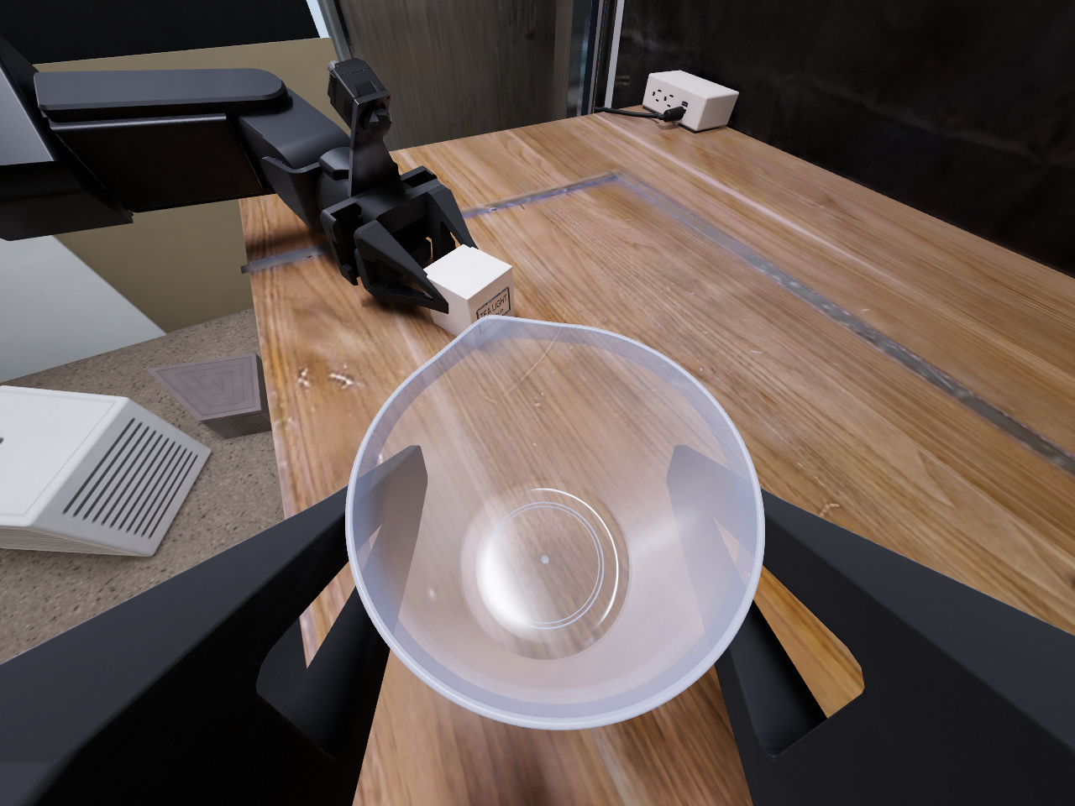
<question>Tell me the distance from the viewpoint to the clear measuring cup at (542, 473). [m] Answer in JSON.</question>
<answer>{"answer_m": 0.156}</answer>
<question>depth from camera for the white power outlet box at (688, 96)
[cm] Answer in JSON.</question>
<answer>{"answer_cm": 55.8}</answer>
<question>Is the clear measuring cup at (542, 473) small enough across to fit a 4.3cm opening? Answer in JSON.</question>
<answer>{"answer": false}</answer>
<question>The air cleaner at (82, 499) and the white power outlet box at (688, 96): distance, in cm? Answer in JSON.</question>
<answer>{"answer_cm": 153.7}</answer>
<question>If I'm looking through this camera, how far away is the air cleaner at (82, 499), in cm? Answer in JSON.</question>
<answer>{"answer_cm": 84.4}</answer>
